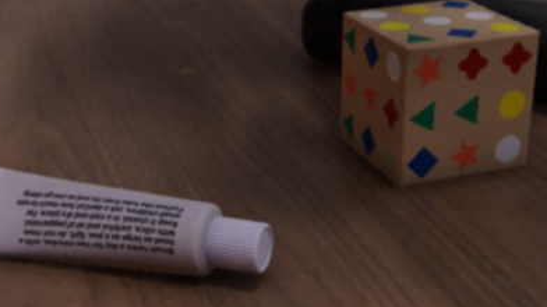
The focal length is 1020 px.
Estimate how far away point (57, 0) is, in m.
0.68
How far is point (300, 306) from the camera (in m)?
0.32
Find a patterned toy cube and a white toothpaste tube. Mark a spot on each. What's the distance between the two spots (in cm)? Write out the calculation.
Patterned toy cube: at (420, 87), depth: about 37.9 cm
White toothpaste tube: at (16, 204), depth: about 35.6 cm
Gap in the image plane: about 15.3 cm
Depth gap = 37.9 - 35.6 = 2.3 cm
Distance = sqrt(gap in the image plane^2 + depth gap^2) = sqrt(15.3^2 + 2.3^2) = 15.5 cm
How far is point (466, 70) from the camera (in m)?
0.38
